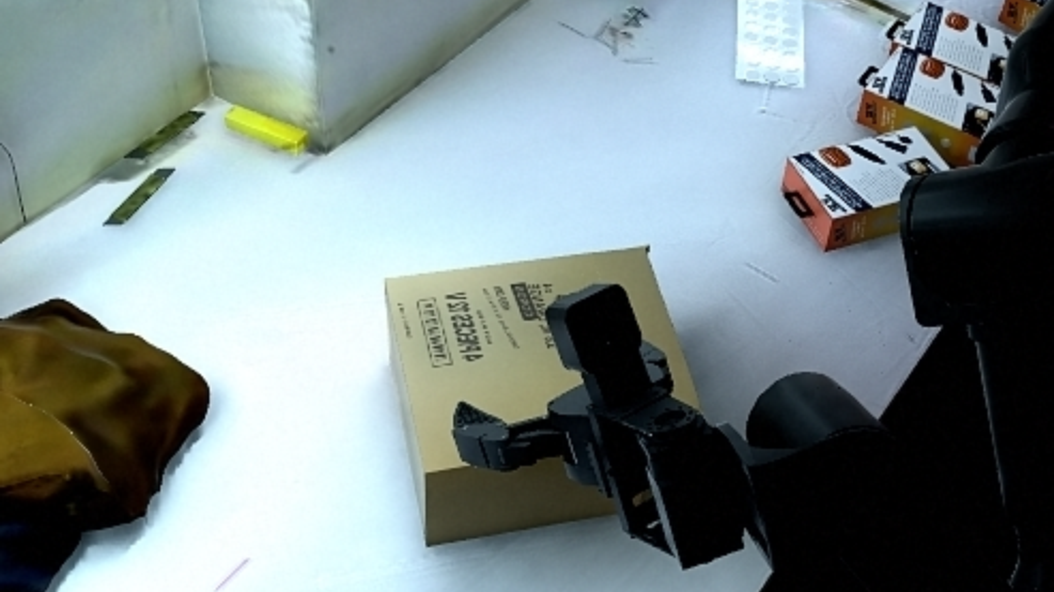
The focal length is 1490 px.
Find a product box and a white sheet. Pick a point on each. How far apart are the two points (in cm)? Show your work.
Product box: at (845, 191), depth ≈ 157.1 cm
White sheet: at (779, 9), depth ≈ 186.1 cm
Gap across the image ≈ 25.0 cm
Depth gap = 186.1 − 157.1 = 29.0 cm
Distance = √(gap across the image² + depth gap²) = √(25.0² + 29.0²) = 38.3 cm
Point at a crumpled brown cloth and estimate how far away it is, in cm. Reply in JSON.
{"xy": [86, 447], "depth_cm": 122.0}
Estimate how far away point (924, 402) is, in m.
2.488
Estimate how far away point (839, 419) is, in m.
0.904
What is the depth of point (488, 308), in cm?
132.7
